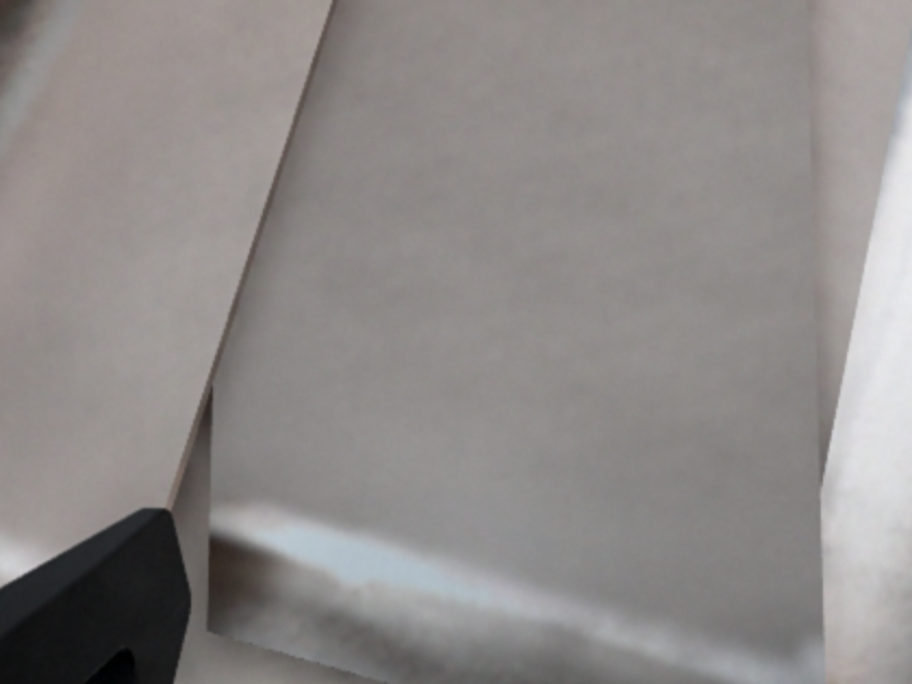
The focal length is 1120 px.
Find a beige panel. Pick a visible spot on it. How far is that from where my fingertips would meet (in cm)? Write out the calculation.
Where the fingertips would meet: at (598, 561), depth ≈ 11.9 cm
Beige panel: at (446, 402), depth ≈ 15.5 cm
Ahead = object depth - fingertip depth = 15.5 - 11.9 = 3.6 cm
Right of the fingertips ≈ -2.0 cm
Down from the fingertips ≈ -1.6 cm
Distance = √(ahead² + right² + down²) = √(3.6² + (-2.0)² + (-1.6)²) = 4.4 cm
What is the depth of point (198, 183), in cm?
16.6
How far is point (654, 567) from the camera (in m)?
0.147
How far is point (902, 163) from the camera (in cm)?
17.5
